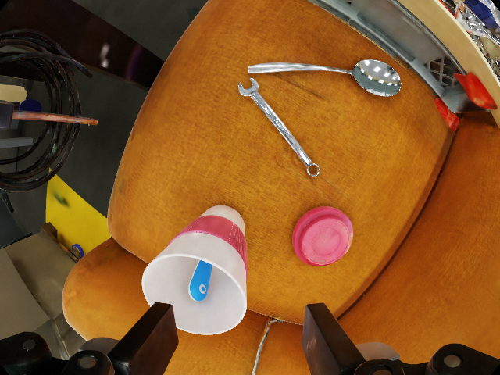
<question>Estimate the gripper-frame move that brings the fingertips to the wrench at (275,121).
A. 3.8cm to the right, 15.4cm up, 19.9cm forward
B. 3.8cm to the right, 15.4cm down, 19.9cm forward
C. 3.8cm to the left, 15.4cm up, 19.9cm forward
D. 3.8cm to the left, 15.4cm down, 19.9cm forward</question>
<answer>A</answer>
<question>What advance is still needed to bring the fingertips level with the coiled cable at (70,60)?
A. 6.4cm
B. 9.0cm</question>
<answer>A</answer>
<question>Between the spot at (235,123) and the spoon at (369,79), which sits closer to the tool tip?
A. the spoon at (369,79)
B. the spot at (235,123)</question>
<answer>B</answer>
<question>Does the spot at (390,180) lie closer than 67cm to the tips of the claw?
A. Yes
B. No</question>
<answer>A</answer>
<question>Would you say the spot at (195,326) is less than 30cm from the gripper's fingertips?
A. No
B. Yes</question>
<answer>B</answer>
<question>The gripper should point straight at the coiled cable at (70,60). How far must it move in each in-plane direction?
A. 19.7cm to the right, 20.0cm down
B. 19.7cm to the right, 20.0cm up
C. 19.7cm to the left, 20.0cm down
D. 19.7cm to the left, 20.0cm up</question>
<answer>D</answer>
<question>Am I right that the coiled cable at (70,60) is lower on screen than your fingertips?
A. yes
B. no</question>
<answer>B</answer>
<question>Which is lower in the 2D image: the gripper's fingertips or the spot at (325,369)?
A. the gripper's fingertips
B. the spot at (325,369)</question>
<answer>B</answer>
